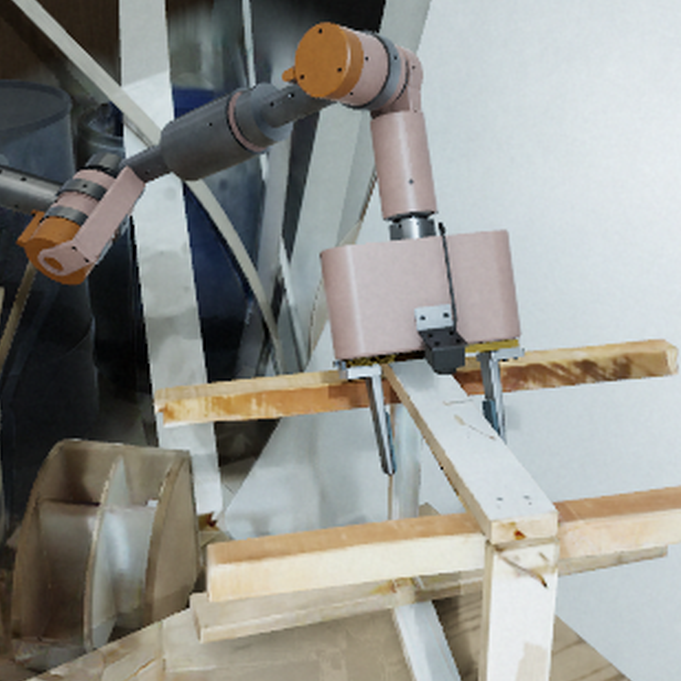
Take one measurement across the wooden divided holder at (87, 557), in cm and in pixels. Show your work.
True size: about 37.3 cm
Opposite edges: (17, 550), (196, 568)
Size in pixels = sqrt((196 - 17)^2 + (568 - 550)^2) = 180 px
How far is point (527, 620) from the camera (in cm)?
58.1
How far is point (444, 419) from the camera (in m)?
0.679
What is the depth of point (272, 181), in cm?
241.1
